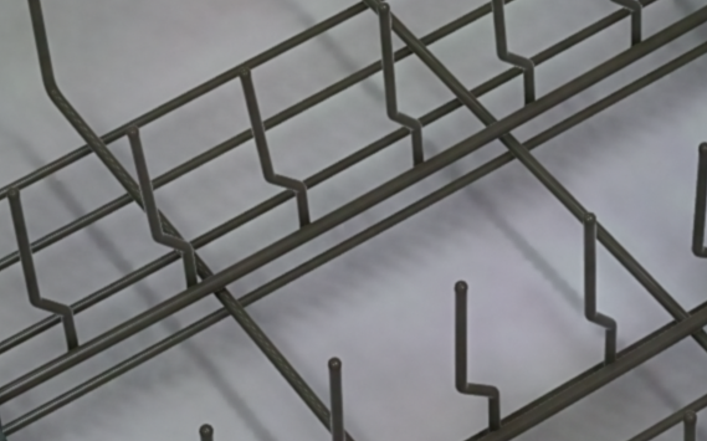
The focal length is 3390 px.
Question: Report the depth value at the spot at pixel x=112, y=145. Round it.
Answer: 115 centimeters

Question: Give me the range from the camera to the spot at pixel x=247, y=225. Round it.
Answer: 113 centimeters

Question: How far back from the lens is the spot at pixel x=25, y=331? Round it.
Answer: 106 centimeters

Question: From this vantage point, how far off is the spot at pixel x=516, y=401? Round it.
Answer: 108 centimeters

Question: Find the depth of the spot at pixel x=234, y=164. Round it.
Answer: 115 centimeters

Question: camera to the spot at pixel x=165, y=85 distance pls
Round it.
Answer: 117 centimeters

